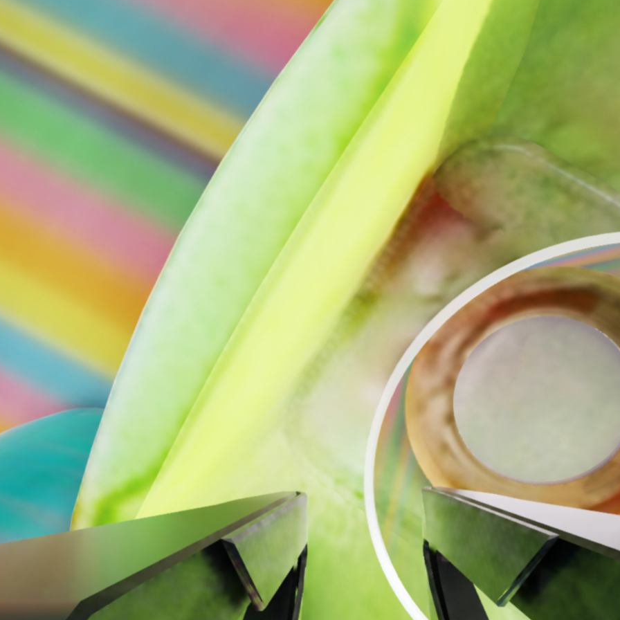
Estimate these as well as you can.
### What's the depth of point column 619, row 205 in this frame?
4.9in.

### What's the depth of point column 466, row 112 in this frame?
4.4in.

### What's the depth of point column 84, row 308 in this frame?
6.7in.

### What's the depth of point column 56, row 374 in this frame?
7.0in.

### What's the depth of point column 425, row 179 in this frame?
5.1in.

### What's the depth of point column 244, row 59 in this frame?
5.7in.

### Say how far point column 84, row 308 is from point column 56, row 374.
1.2in.

### Point column 418, row 317 — depth?
5.7in.

